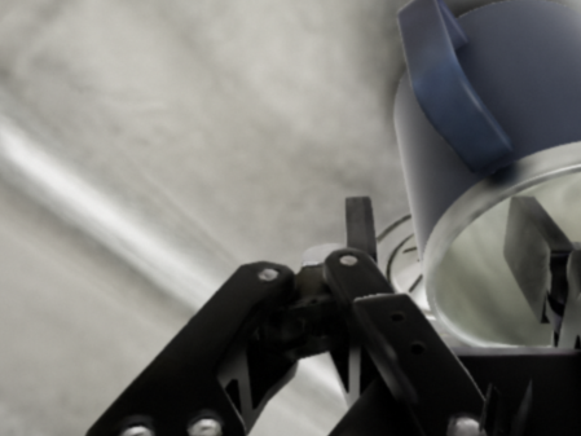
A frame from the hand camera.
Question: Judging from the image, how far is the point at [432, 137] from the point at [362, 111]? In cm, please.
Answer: Estimated: 6.9 cm.

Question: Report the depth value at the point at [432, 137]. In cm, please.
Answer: 17.9 cm.

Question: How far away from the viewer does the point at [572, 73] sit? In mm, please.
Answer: 160 mm, roughly.

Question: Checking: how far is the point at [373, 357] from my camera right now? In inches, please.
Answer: Approximately 3.8 in.

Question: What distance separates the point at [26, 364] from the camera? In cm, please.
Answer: That's 22.4 cm.

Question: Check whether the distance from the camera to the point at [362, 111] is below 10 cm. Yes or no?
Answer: No.

